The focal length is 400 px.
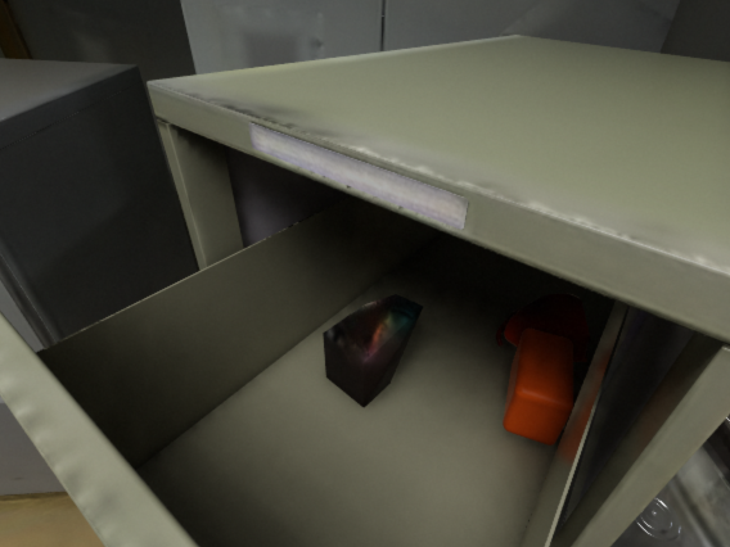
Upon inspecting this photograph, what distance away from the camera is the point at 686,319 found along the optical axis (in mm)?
131

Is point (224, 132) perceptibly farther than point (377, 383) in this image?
No

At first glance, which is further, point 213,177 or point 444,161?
point 213,177

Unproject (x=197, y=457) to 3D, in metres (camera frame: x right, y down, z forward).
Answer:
(-0.159, 0.178, 0.407)

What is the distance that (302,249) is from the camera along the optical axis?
1.491ft

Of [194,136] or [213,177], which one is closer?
[194,136]

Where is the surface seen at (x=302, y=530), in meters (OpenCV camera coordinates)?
(-0.050, 0.220, 0.353)

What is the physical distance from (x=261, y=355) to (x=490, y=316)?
12.35 inches

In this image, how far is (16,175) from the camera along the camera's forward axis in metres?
0.52

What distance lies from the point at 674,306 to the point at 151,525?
165 mm

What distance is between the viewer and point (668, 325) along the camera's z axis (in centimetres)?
29.1

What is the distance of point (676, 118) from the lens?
0.877 feet

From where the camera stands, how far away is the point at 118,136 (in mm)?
730

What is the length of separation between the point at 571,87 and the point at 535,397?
293 millimetres

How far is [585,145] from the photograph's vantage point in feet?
0.69

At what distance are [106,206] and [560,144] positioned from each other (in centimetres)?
72.5

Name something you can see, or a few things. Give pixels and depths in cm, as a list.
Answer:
- dark pouch [378, 348]: 39.2 cm

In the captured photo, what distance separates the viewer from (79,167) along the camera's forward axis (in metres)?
0.63
